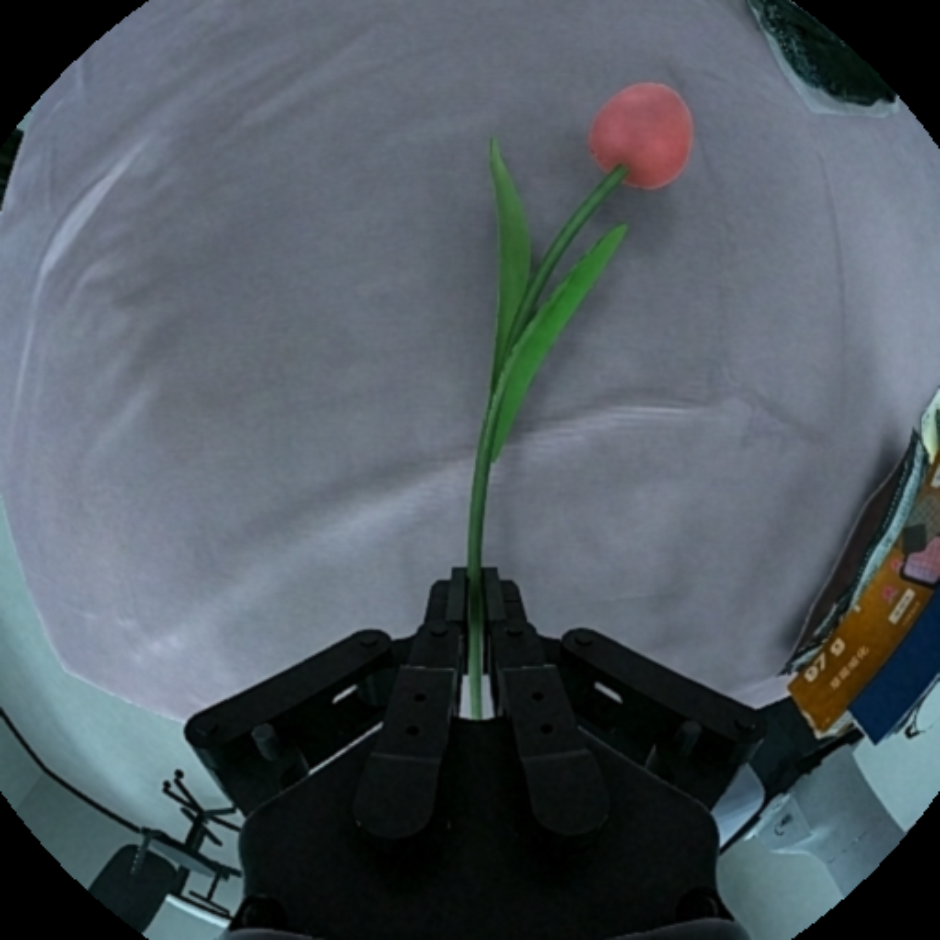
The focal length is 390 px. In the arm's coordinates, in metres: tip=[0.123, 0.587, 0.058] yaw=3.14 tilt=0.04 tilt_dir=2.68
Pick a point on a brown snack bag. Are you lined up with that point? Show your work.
Brown snack bag: pixel (863, 546)
Going straight down, the gripper lands at: (471, 550)
Error right in the picture ≈ 0.261 m
Error up in the picture ≈ -0.011 m
Picture right, in the arm's axes = (cos(yaw), sin(yaw)) = (cos(3.14), sin(3.14)) = (-1.000, 0.002)
Picture up, in the arm's axes = (-sin(yaw), cos(yaw)) = (-0.002, -1.000)
Move = error right × picture right + error up × picture up = 0.261 × (-1.000, 0.002) + (-0.011) × (-0.002, -1.000) = (-0.261, 0.012) m
New position = tip + move = (0.123, 0.587) + (-0.261, 0.012) = (-0.138, 0.599) m
Distance to move = √((-0.261)² + 0.012²) = 0.261 m
Lined up (within 0.02 m)? 0.261 ≥ 0.02, so no
